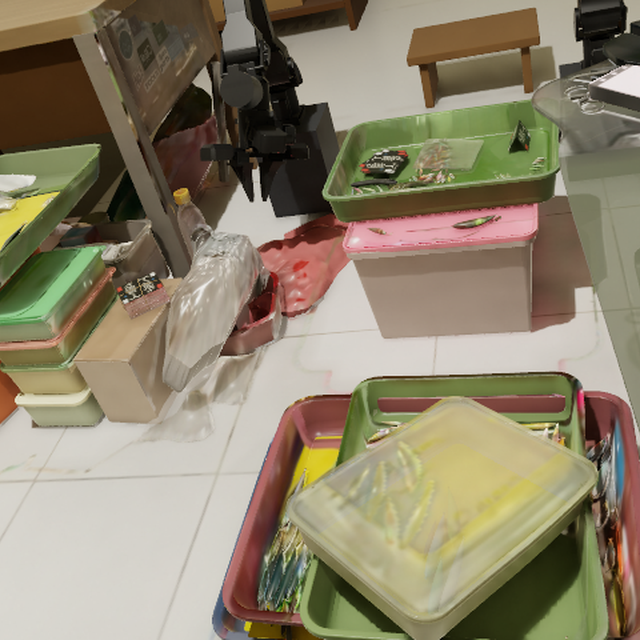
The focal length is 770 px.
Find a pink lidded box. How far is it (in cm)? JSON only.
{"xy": [440, 224], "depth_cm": 114.2}
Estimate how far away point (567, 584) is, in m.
0.714
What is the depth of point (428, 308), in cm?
119.6
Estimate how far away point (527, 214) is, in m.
1.113
